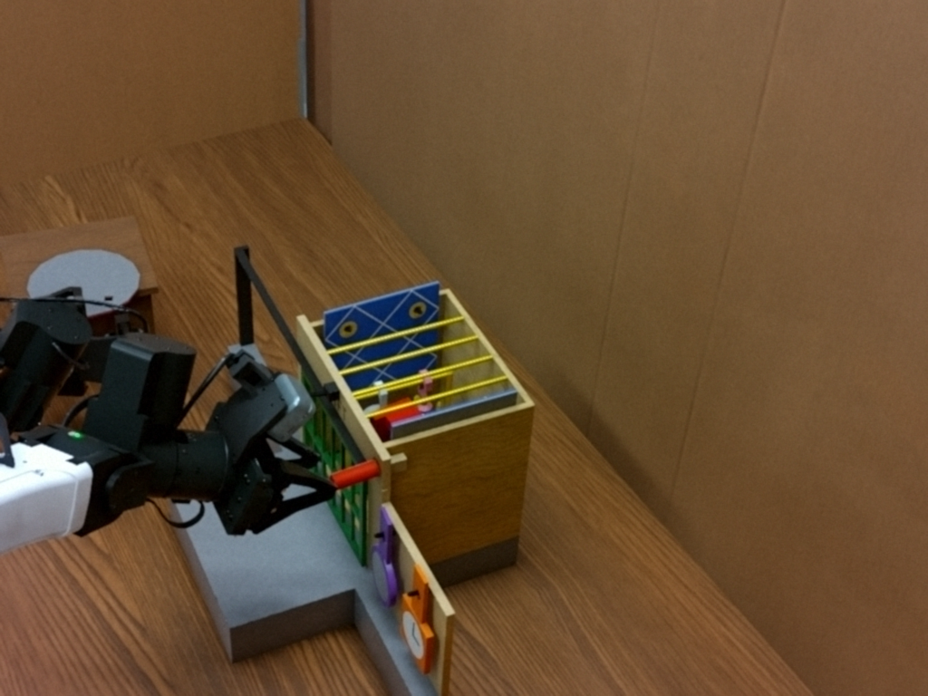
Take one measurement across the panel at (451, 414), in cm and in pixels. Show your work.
Actual size ≈ 12.5 cm
Opposite edges: (390, 432), (517, 396)
Size in pixels = √((517 − 390)² + (432 − 396)²) = 132 px
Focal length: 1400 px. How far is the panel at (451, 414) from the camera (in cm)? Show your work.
Depth = focal length × actual size / size in pixels = 1400 × 12.5 / 132 = 132.6 cm
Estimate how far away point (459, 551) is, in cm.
137.8
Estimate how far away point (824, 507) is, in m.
1.239
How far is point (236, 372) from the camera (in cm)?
112.0
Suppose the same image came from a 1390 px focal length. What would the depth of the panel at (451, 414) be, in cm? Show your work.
Depth = focal length × actual size / size in pixels = 1390 × 12.5 / 132 = 131.6 cm
